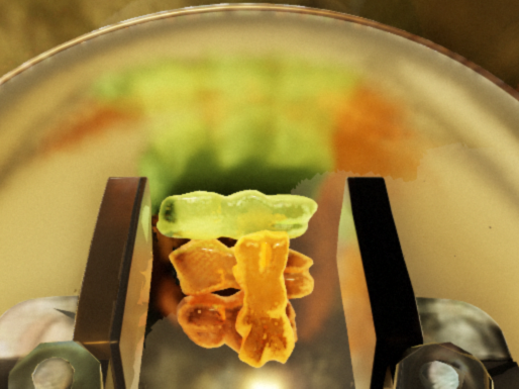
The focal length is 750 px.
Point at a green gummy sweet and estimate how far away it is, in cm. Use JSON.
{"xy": [177, 211], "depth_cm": 15.2}
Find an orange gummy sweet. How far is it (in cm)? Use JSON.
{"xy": [271, 343], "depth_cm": 15.2}
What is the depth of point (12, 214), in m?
0.141
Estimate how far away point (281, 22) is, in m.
0.115
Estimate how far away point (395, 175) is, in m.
0.149
